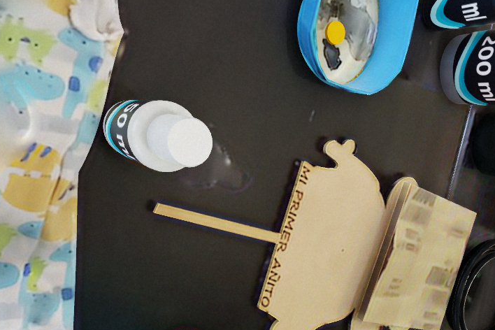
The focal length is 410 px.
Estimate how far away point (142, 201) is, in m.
0.252
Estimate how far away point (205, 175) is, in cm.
26.8
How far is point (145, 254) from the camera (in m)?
0.256
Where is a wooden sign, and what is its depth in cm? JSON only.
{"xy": [331, 249], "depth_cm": 31.5}
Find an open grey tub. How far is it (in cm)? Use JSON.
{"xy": [490, 54], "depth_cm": 31.4}
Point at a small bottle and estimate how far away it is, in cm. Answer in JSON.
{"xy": [131, 132], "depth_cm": 18.5}
